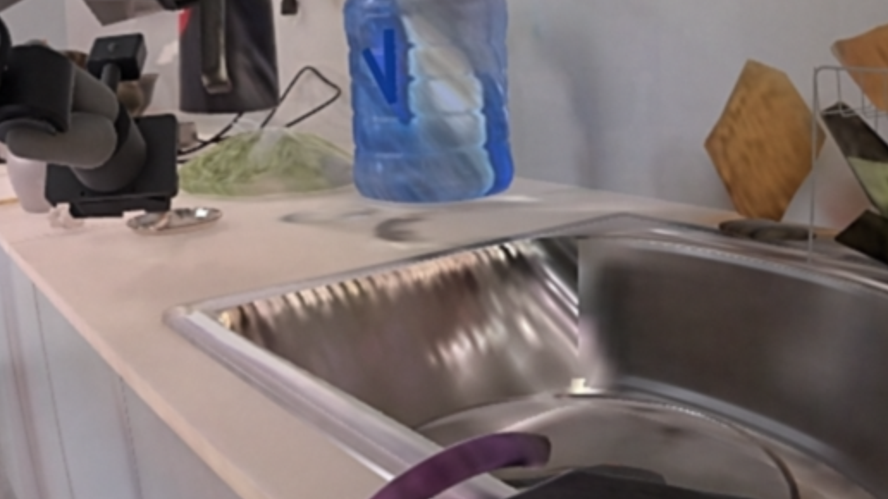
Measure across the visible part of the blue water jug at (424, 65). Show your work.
True span: about 17.2 cm
Endpoints: (349, 68), (507, 62)
Span in the image = sqrt((507 - 349)^2 + (68 - 62)^2) = 158 px
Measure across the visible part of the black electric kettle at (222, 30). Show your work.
True span: about 14.2 cm
Endpoints: (178, 30), (274, 30)
Span in the image = 274 - 178 = 96 px
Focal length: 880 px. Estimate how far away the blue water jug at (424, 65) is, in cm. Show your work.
Depth = focal length * true span / span in the image = 880 * 17.2 / 158 = 95.8 cm
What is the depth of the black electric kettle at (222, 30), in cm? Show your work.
Depth = focal length * true span / span in the image = 880 * 14.2 / 96 = 130.2 cm
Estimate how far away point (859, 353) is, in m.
0.545
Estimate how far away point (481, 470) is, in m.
0.306
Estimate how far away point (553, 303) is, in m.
0.752
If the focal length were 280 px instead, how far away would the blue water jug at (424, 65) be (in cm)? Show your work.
Depth = focal length * true span / span in the image = 280 * 17.2 / 158 = 30.5 cm
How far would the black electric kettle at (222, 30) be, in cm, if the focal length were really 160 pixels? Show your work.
Depth = focal length * true span / span in the image = 160 * 14.2 / 96 = 23.7 cm
